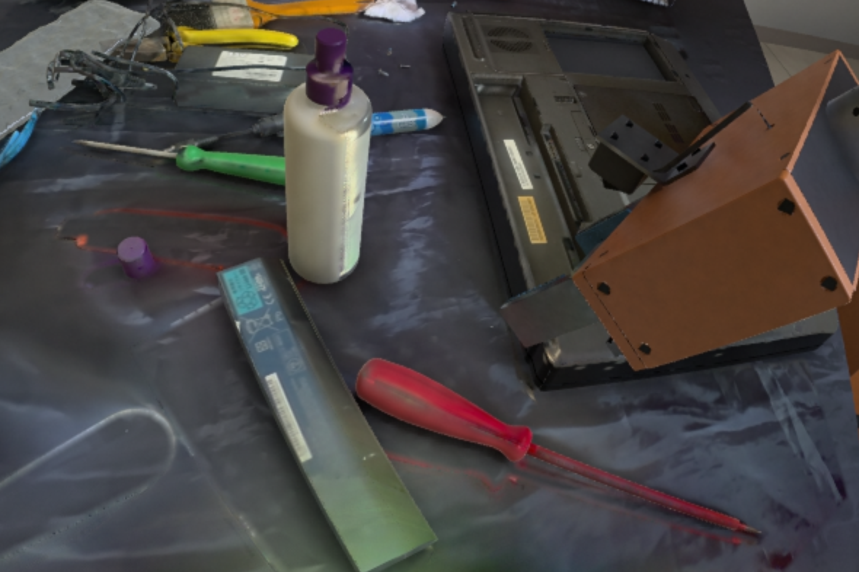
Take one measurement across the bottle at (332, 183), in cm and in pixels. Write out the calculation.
True size ≈ 4.5 cm
Endpoints: (285, 183), (365, 183)
Size in pixels = 365 − 285 = 80 px
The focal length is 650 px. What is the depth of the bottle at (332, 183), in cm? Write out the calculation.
Distance = focal length × true size ÷ size in pixels = 650 × 4.5 ÷ 80 = 36.6 cm
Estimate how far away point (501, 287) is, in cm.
43.5
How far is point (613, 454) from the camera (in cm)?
36.4
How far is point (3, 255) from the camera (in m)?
0.37
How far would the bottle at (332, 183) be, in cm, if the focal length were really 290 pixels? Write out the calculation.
Distance = focal length × true size ÷ size in pixels = 290 × 4.5 ÷ 80 = 16.3 cm
